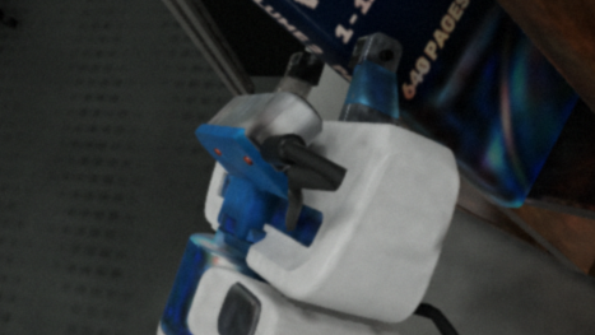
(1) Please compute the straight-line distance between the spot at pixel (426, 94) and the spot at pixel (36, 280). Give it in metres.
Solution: Roughly 1.53 m.
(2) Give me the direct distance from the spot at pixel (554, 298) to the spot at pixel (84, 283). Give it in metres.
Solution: Roughly 1.34 m.
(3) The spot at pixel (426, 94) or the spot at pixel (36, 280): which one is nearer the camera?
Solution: The spot at pixel (426, 94).
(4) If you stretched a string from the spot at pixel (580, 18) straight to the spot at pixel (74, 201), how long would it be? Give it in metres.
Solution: Roughly 1.59 m.
